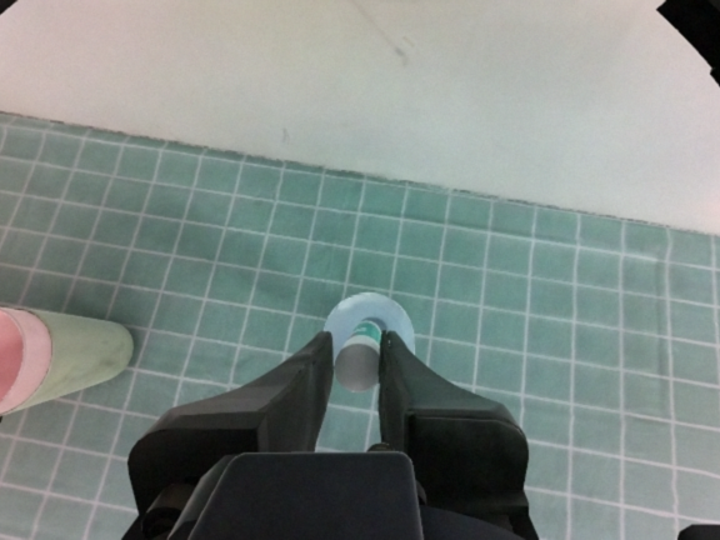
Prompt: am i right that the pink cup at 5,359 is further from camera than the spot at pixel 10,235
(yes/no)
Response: no

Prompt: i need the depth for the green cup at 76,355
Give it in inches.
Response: The camera is 9.3 in from the green cup at 76,355.

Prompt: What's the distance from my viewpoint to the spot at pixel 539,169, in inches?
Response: About 9.8 in.

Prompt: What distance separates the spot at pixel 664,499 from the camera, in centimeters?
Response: Its depth is about 23.9 cm.

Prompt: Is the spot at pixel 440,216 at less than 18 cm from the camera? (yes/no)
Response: no

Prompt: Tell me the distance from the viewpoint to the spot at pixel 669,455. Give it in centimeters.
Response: Depth: 24.5 cm.

